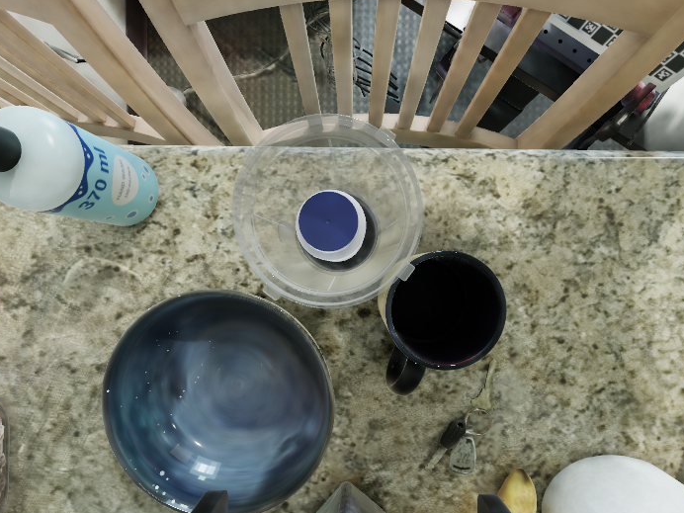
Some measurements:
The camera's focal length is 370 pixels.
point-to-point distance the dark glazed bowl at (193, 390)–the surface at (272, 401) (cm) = 7.5
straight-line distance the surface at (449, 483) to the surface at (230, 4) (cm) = 47.8
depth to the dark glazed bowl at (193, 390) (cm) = 34.6
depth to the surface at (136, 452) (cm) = 30.4
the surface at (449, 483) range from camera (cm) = 34.3
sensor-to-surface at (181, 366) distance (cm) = 34.8
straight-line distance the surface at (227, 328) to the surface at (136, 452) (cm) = 12.3
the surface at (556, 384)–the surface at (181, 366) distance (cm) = 35.6
